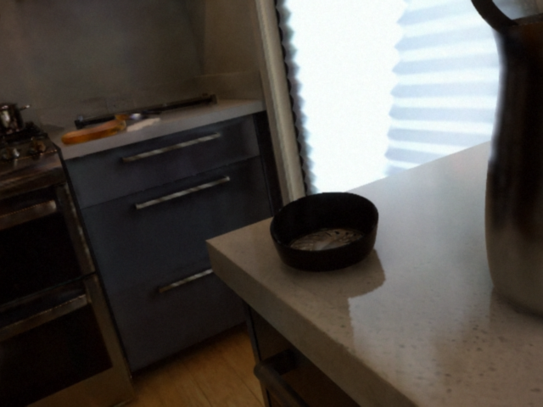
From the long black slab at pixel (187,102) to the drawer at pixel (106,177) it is 1.7 feet.
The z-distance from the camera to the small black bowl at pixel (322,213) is 1.4 feet.
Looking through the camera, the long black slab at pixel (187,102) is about 6.1 feet away.
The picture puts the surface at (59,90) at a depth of 6.4 feet.
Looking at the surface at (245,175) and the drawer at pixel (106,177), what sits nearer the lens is the drawer at pixel (106,177).
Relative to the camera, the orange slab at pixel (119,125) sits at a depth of 5.1 feet.
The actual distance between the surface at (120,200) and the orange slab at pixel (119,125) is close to 0.8 feet.
